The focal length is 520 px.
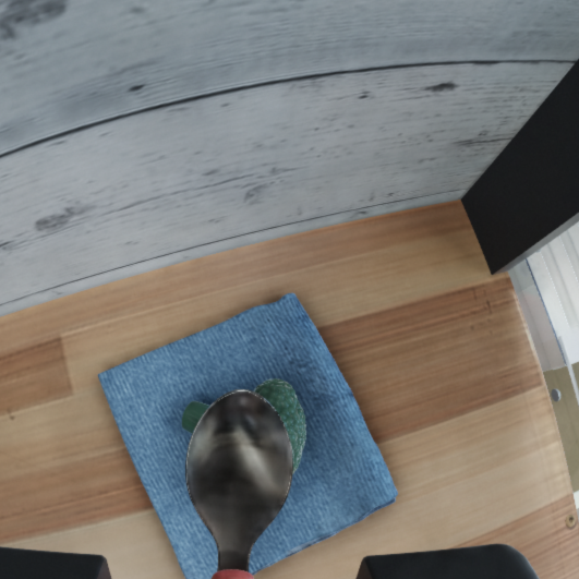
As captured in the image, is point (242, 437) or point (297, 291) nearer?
point (242, 437)

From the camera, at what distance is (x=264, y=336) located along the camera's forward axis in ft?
0.760

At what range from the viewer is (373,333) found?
0.245 m

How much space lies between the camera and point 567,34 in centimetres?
14.6

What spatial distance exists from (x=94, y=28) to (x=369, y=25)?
0.070 m

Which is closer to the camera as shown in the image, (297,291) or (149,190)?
(149,190)

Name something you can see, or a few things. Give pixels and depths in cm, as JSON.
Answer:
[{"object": "spoon", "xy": [232, 460], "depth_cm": 15.0}]

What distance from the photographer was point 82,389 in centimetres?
22.1

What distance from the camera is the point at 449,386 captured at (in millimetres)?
242

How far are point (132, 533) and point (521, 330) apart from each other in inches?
8.54

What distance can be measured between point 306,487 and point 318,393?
42 millimetres

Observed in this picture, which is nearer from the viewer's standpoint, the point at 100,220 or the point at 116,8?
the point at 116,8

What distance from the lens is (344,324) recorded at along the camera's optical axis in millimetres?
245

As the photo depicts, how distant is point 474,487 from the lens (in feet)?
0.748

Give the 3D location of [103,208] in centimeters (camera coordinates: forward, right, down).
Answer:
(17.3, -6.4, -3.0)

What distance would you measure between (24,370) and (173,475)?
0.288ft

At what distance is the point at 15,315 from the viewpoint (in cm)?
22.8

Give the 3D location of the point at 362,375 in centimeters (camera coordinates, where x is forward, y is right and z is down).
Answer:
(23.8, 3.4, 3.9)
